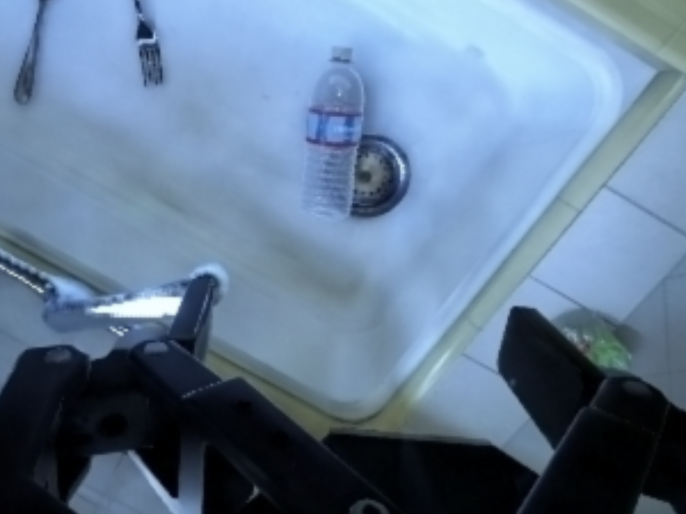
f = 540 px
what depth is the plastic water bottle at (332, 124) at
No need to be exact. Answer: ~62 centimetres
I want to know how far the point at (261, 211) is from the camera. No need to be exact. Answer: ~72 centimetres
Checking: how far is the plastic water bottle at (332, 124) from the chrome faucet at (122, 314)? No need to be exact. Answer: ~35 centimetres
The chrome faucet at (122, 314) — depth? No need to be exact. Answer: ~37 centimetres
